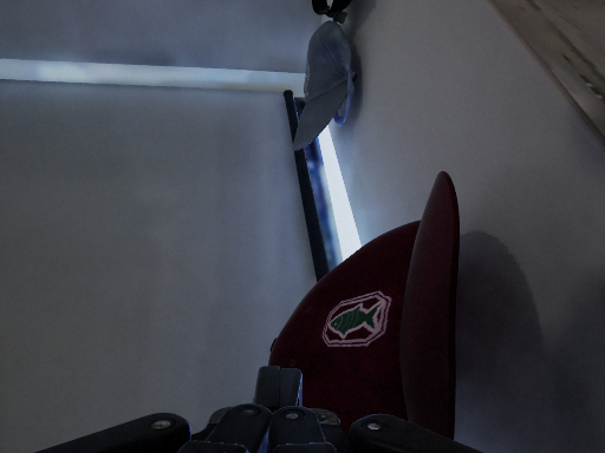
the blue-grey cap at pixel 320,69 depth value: 27 inches
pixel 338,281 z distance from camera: 13 inches
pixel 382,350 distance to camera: 10 inches
